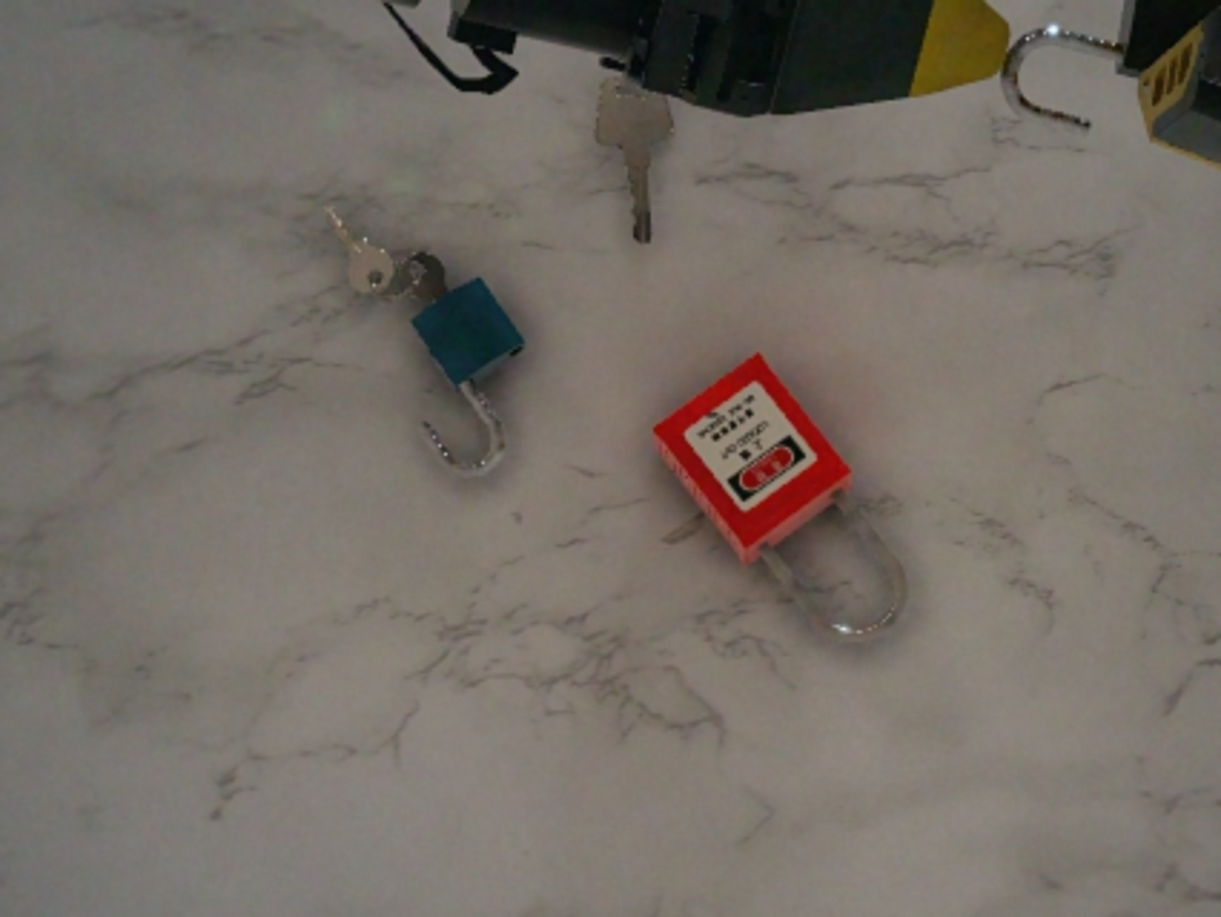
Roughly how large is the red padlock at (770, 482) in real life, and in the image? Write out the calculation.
Actual span ≈ 8.6 cm
Endpoints: (701, 392), (885, 630)
Apparent span = √((885 - 701)² + (630 - 392)²) = 301 px
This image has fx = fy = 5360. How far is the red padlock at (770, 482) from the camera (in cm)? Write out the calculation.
Distance from the camera = focal length × actual span / apparent span = 5360 × 8.6 / 301 = 153.1 cm
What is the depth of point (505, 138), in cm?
158.1
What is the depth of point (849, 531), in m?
1.549
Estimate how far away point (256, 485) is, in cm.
155.3
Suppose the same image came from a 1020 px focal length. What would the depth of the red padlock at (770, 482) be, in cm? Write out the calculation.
Distance from the camera = focal length × actual span / apparent span = 1020 × 8.6 / 301 = 29.1 cm
